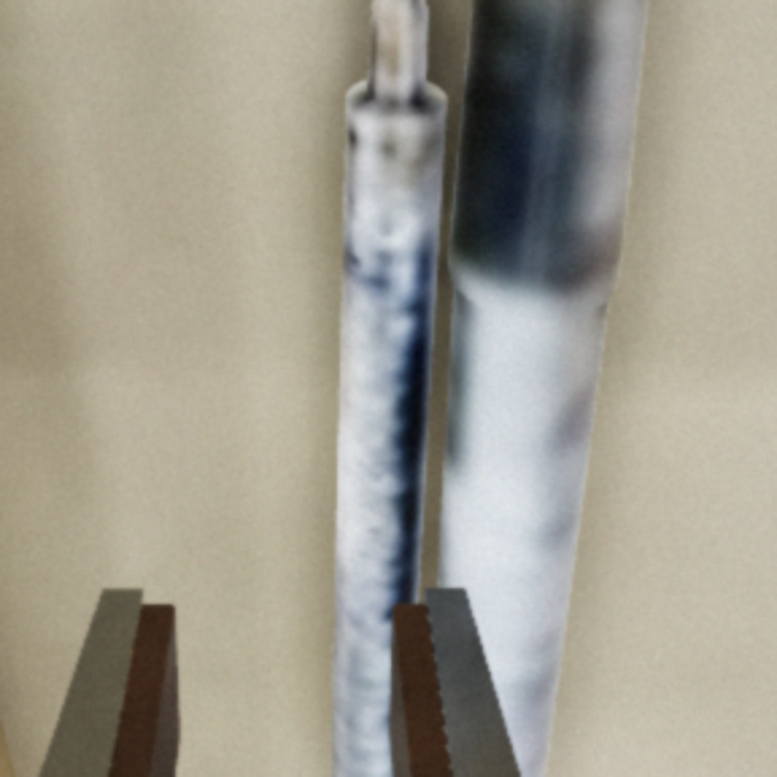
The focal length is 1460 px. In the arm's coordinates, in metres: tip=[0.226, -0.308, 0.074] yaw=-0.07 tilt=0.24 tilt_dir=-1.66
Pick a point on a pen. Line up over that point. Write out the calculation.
Pen: at (414, 136)
Where the gripper would land: (291, 310)
Error right in the picture ≈ 0.014 m
Error up in the picture ≈ 0.029 m
Picture right, in the arm's axes = (cos(yaw), sin(yaw)) = (cos(-0.07), sin(-0.07)) = (0.998, -0.070)
Picture up, in the arm's axes = (-sin(yaw), cos(yaw)) = (0.070, 0.998)
Move = error right · picture right + error up · picture up = 0.014 · (0.998, -0.070) + 0.029 · (0.070, 0.998) = (0.016, 0.028) m
Goal = tip + move = (0.226, -0.308) + (0.016, 0.028) = (0.242, -0.280) m
Length of the move = √(0.016² + 0.028²) = 0.032 m
Lined up before the move (within 0.02 m)? 0.032 ≥ 0.02, so no
